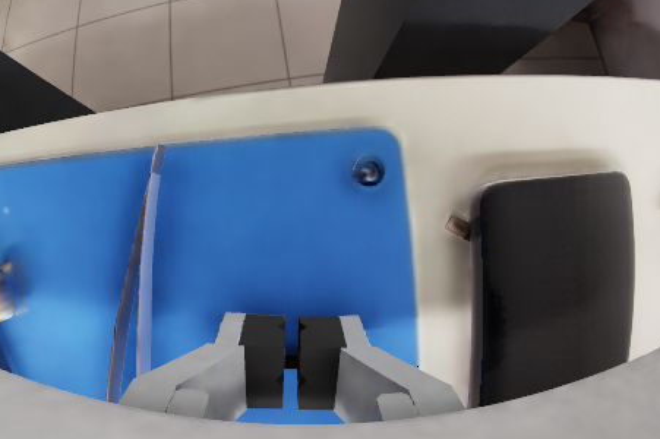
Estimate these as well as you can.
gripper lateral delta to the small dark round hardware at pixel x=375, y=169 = 0.02 m to the right.
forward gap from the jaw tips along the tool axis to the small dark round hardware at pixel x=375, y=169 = 0.01 m.
